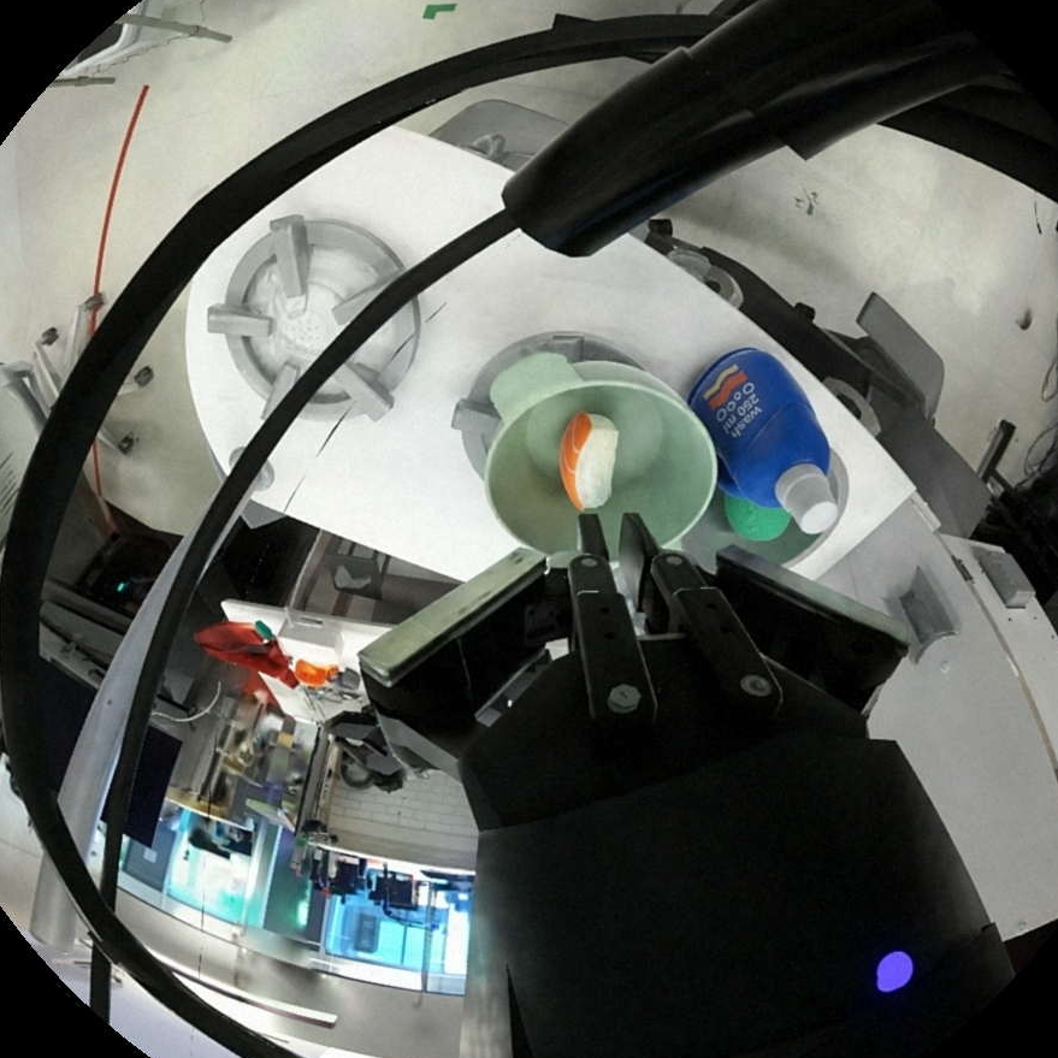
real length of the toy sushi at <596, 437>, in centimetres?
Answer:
Approximately 5.4 centimetres.
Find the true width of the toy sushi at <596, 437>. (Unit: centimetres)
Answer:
Approximately 3.0 centimetres.
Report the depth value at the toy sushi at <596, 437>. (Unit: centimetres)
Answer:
Approximately 23.0 centimetres.
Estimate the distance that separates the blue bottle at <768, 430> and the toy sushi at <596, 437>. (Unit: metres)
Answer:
Approximately 0.088 metres.
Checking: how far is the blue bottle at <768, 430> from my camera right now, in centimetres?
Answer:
Approximately 19.5 centimetres.
